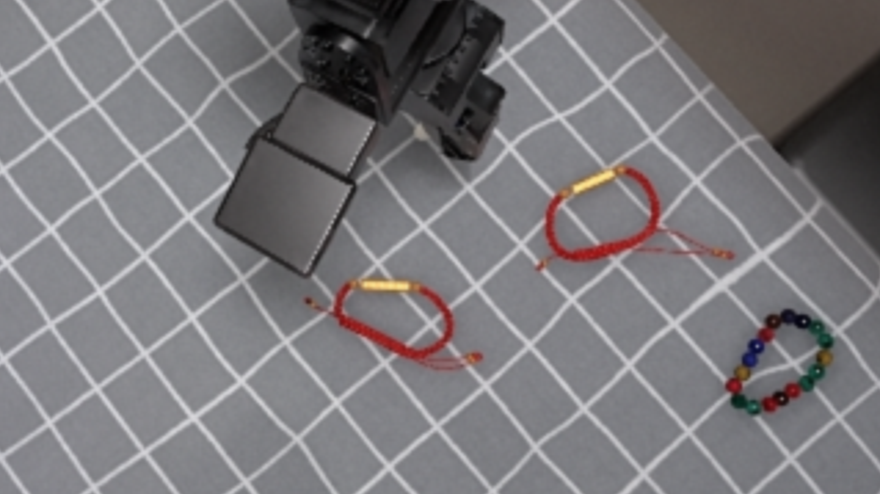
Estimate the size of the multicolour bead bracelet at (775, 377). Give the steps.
Actual span ≈ 7.0 cm
Edges: (754, 416), (810, 317)
Span in the image = sqrt((810 - 754)^2 + (416 - 317)^2) = 114 px
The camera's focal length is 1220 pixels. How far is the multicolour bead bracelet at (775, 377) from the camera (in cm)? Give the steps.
Distance from the camera = focal length * actual span / span in the image = 1220 * 7.0 / 114 = 74.9 cm
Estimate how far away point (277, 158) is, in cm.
52.0
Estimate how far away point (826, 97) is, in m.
1.103
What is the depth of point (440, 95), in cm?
56.4
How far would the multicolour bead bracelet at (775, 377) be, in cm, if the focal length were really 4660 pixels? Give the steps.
Distance from the camera = focal length * actual span / span in the image = 4660 * 7.0 / 114 = 286.1 cm
